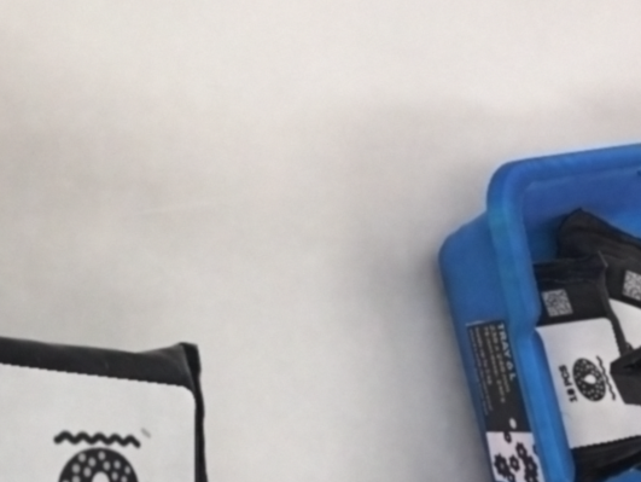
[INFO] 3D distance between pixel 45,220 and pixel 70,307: 4 cm
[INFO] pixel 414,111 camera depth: 53 cm
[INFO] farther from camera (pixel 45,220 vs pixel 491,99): pixel 491,99
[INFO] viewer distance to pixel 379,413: 47 cm
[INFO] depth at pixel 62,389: 19 cm
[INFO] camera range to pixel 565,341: 49 cm
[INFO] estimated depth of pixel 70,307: 39 cm
